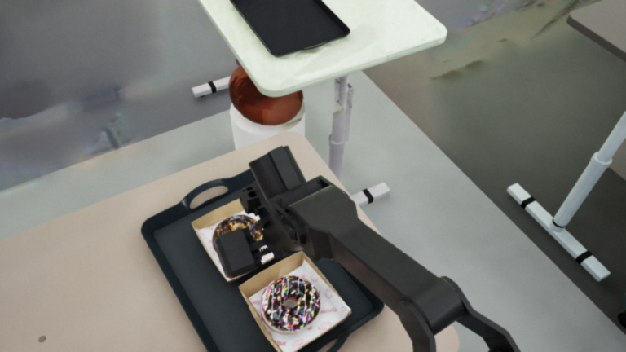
farther item, pixel <67, 187> vs the dark donut at pixel <271, 309> ... Pixel <67, 187>
farther item, pixel <253, 280> vs pixel <18, 207> ... Pixel <18, 207>
farther item, the brown cardboard box at pixel <255, 283> vs pixel <260, 143> ... Pixel <260, 143>
farther item, pixel <403, 139> vs pixel <363, 307> ... Pixel <403, 139>
pixel <393, 144> distance from viewpoint ... 235.7 centimeters
the dark donut at pixel <271, 309> to the brown cardboard box at pixel <255, 283> dist ... 6.4 centimeters
spatial distance pixel <363, 307> to pixel <393, 144> ... 157.4 centimeters
straight-line distance pixel <18, 207> to pixel <260, 143> ... 150.3 centimeters
